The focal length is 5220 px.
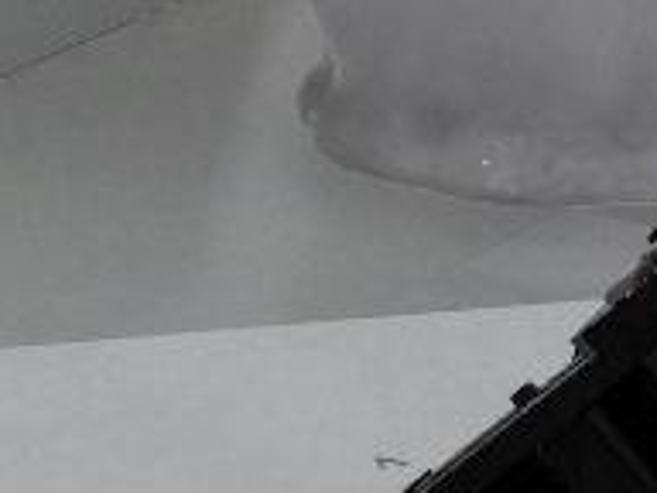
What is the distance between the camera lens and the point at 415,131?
0.667 metres

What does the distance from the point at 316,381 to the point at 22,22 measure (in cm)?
13.2

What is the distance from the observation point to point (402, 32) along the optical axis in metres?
0.657

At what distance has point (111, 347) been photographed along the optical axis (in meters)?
0.603

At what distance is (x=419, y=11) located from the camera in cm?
65.2

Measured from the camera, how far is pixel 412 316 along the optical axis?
61.3cm

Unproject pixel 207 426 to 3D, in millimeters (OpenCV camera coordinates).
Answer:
(-13, 20, 581)

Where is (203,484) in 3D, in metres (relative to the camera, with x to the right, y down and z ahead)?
(-0.013, 0.026, 0.565)

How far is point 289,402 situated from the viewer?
0.587 meters

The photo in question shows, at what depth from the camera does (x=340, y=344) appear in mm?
604

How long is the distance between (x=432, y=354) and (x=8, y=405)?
5.0cm

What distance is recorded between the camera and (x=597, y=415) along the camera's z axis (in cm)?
44.3

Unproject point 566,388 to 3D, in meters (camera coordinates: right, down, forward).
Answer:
(0.020, 0.012, 0.441)

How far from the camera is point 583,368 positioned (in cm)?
44.0
